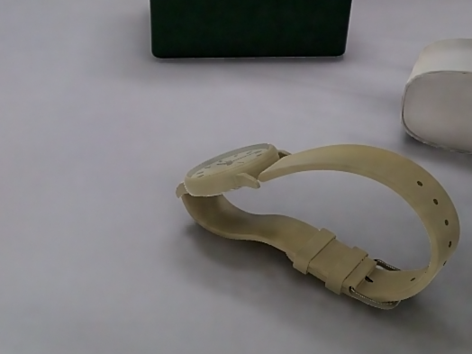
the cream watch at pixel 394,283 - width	0.042 meters
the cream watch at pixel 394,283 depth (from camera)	0.196 meters
